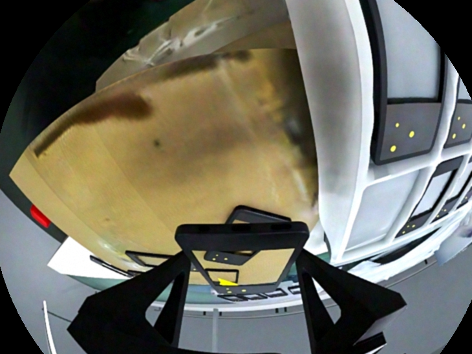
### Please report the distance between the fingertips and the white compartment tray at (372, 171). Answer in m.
0.115 metres

